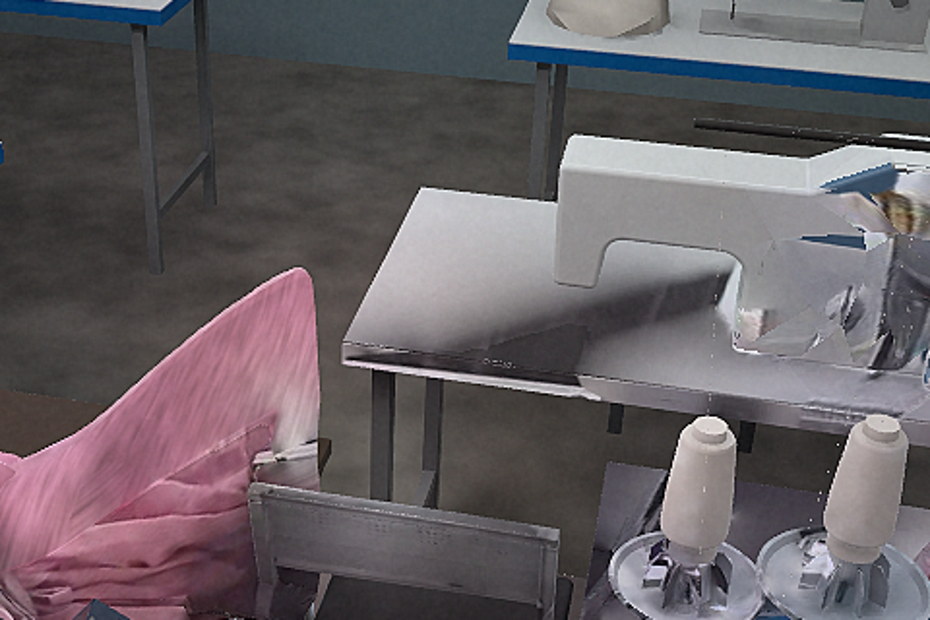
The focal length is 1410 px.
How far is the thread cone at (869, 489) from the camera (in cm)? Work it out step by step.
Physical span ≈ 5.2 cm
Edges: (833, 481), (900, 496)
Span in pixels = √((900 - 833)² + (496 - 481)²) = 69 px
Distance = focal length × physical span / span in pixels = 1410 × 5.2 / 69 = 106.3 cm
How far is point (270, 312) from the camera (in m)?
1.770
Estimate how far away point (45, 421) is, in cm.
215.5
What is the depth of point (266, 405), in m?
1.687
